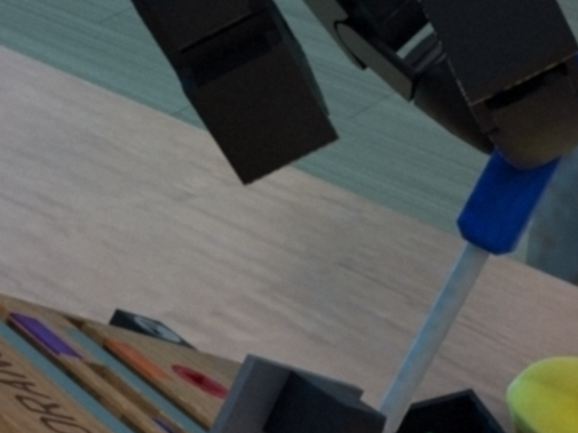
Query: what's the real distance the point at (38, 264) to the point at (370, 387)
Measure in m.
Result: My estimate is 0.172 m.
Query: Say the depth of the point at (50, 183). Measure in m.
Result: The depth is 0.798 m.
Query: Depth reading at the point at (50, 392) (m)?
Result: Close to 0.403 m.
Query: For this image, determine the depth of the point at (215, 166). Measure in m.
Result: It's roughly 0.809 m from the lens.
